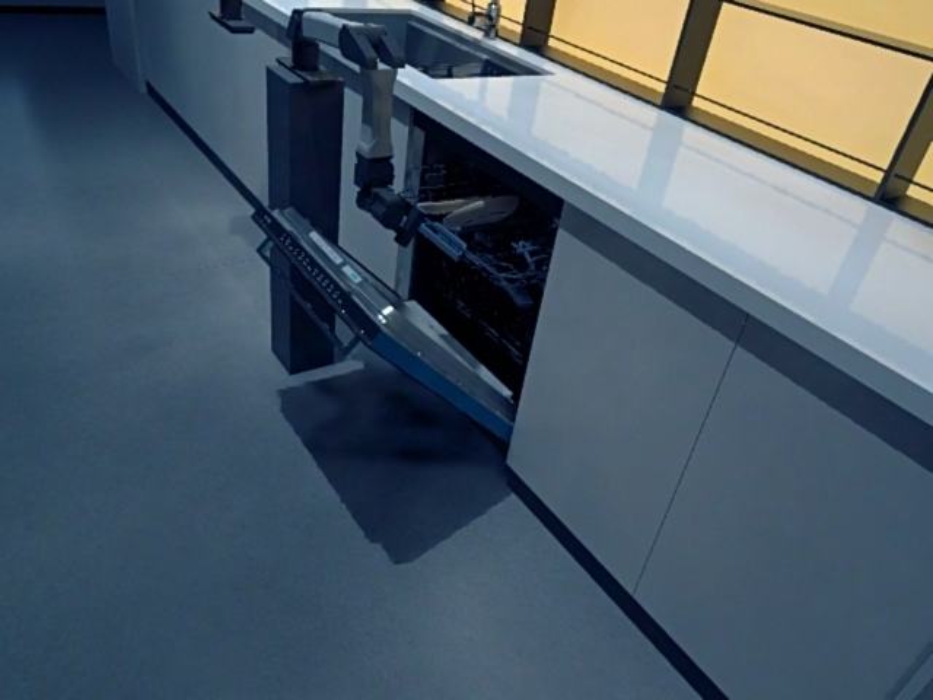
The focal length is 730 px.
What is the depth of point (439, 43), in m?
2.468
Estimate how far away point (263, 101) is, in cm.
261.4
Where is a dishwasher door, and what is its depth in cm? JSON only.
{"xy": [330, 264], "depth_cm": 152.7}
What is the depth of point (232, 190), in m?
3.134
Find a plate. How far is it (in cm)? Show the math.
Location: (508, 203)
Endpoints: (443, 220), (517, 205)
Apparent span = √((517 − 443)² + (220 − 205)²) = 76 px
Actual span ≈ 18.1 cm
Distance = focal length × actual span / apparent span = 730 × 18.1 / 76 = 173.9 cm
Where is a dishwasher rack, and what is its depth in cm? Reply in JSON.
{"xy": [487, 250], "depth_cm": 180.4}
